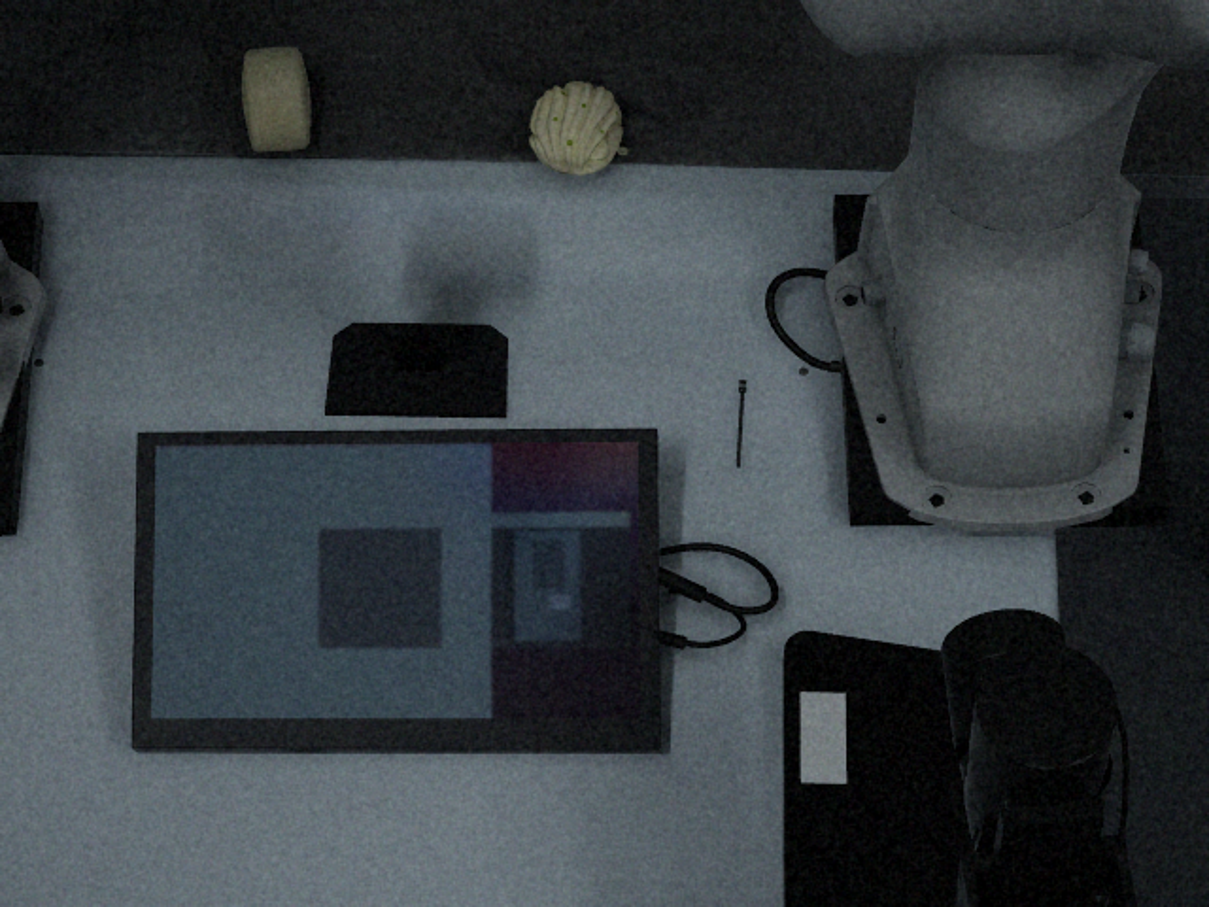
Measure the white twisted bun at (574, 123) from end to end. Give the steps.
Physical size ≈ 5.5 cm
Endpoints: (568, 83), (582, 175)
Size in the image = √((582 − 568)² + (175 − 83)²) = 93 px
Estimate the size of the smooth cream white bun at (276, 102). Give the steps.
Physical size ≈ 6.0 cm
Endpoints: (273, 47), (279, 151)
Size in the image = √((279 − 273)² + (151 − 47)²) = 104 px
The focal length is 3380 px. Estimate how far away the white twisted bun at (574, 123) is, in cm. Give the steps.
Depth = focal length × physical size / size in the image = 3380 × 5.5 / 93 = 199.9 cm
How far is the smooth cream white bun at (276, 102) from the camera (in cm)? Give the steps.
Depth = focal length × physical size / size in the image = 3380 × 6.0 / 104 = 195.0 cm
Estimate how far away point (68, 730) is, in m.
1.761
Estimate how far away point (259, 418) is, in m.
1.862
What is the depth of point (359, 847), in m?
1.726
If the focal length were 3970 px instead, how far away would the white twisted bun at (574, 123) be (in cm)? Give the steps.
Depth = focal length × physical size / size in the image = 3970 × 5.5 / 93 = 234.8 cm
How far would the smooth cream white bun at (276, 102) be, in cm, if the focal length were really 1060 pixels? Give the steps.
Depth = focal length × physical size / size in the image = 1060 × 6.0 / 104 = 61.2 cm
